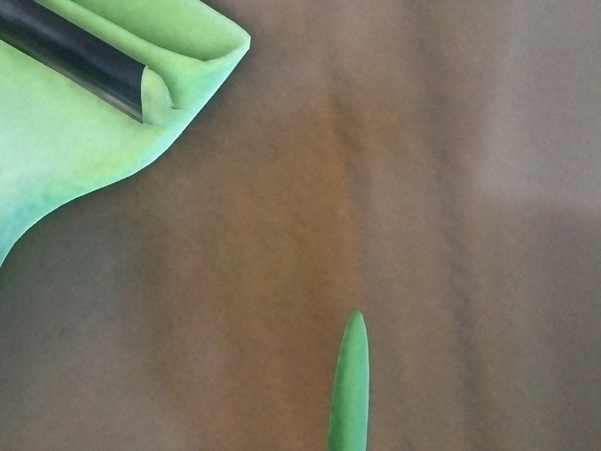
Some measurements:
**Question:** distance camera the spot at pixel (140,63)
Measure in mm.
**Answer:** 104 mm.

**Question:** How far does the spot at pixel (180,243) sit from the spot at pixel (140,63)? Measure in mm.
**Answer:** 51 mm.

**Question:** Is distance camera to the spot at pixel (180,243) smaller than 60 mm?
**Answer:** No.

**Question:** I want to know how far the spot at pixel (353,173) is from the camera. Measure in mm.
**Answer:** 145 mm.

**Question:** what's the real distance the spot at pixel (380,102) to the spot at pixel (452,301)
Measure in mm.
**Answer:** 52 mm.

**Question:** How far does the camera sit from the spot at pixel (146,290)? Measure in mm.
**Answer:** 147 mm.

**Question:** what is distance of the spot at pixel (370,333) to the camera
Measure in mm.
**Answer:** 158 mm.

**Question:** What depth does the camera see the spot at pixel (452,301) at? Measure in mm.
**Answer:** 158 mm.

